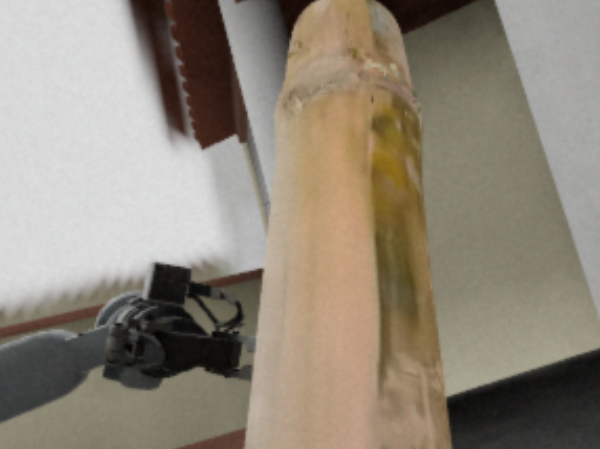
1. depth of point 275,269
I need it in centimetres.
20.3 cm
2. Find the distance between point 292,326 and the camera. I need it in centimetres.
17.5 cm
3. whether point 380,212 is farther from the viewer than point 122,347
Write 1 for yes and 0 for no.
0
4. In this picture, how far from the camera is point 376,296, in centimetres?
17.7 cm
